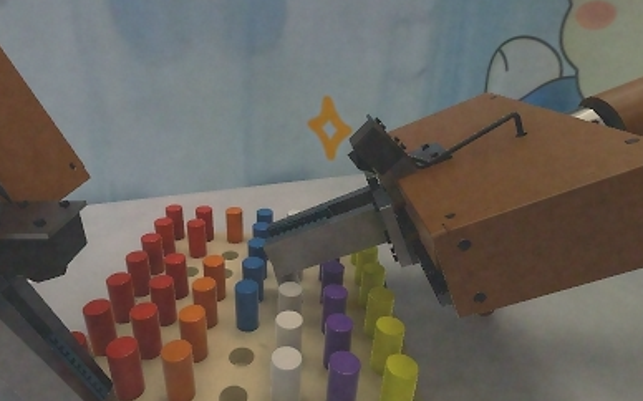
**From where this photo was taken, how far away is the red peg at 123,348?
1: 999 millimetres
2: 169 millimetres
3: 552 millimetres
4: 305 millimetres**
2

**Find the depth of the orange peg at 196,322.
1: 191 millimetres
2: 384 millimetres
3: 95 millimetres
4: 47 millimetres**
1

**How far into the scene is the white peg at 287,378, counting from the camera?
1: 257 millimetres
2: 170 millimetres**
2

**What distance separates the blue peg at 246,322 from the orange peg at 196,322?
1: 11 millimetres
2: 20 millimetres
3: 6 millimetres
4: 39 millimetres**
4

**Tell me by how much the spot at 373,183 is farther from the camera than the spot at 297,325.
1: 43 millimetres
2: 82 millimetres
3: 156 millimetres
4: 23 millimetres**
1

